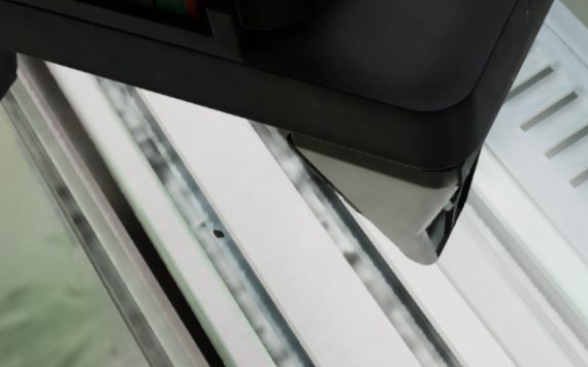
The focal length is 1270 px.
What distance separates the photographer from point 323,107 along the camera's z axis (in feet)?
0.462

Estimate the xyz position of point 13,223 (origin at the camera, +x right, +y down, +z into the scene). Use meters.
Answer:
(-0.079, 0.011, 0.361)

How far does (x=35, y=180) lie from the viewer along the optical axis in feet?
1.202

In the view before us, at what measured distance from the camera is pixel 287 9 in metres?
0.134

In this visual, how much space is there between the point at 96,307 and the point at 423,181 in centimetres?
20.9

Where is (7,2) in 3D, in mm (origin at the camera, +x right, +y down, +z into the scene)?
(-35, -22, 153)

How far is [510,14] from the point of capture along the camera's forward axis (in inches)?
5.49

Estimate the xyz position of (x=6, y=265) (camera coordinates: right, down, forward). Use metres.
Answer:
(-0.080, 0.023, 0.354)

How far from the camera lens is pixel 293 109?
5.66 inches

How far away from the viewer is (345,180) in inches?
6.40

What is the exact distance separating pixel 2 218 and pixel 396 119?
0.246 meters

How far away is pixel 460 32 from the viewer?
0.139m

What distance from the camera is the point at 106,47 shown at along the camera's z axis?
151 mm

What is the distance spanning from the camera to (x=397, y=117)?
0.445ft
